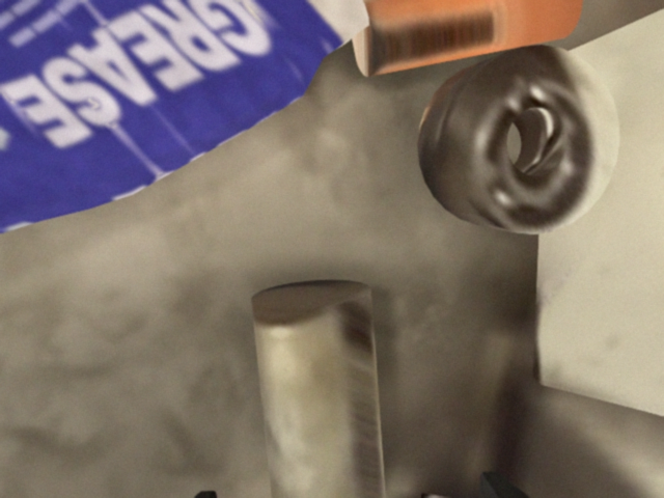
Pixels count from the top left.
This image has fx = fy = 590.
The bearing at pixel (476, 131) appears at a camera distance of 14.9 cm.
Measured point to point, the surface at (385, 34) and the metal cylinder at pixel (332, 459) are 10.7 cm apart.
The surface at (322, 7) lies at roughly 14.3 cm from the camera.
From where the picture was taken, the surface at (654, 404) is about 13.7 cm away.
The Euclidean distance from the bearing at pixel (476, 131) to the surface at (587, 190) measures 3.6 cm.
In this image, the depth of the metal cylinder at pixel (332, 459) is roughly 14.5 cm.
